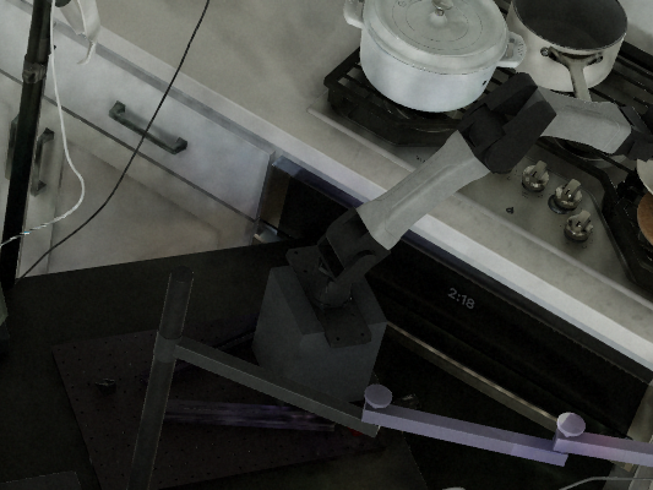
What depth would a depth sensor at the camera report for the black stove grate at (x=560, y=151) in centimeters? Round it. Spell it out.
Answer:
three hundred sixty-seven centimetres
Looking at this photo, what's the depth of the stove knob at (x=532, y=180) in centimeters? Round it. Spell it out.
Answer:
three hundred sixty-two centimetres
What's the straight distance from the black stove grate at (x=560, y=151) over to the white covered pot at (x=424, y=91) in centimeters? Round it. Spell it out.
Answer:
twenty-five centimetres
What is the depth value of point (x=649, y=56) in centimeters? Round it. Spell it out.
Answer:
three hundred eighty-nine centimetres
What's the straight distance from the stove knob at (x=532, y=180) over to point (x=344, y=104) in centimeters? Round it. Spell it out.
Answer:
thirty-five centimetres
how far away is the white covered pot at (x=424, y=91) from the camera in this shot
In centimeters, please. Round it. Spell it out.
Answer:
three hundred sixty-two centimetres
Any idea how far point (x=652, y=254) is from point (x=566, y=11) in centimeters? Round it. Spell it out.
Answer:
fifty centimetres
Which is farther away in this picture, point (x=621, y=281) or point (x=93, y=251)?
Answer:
point (x=93, y=251)
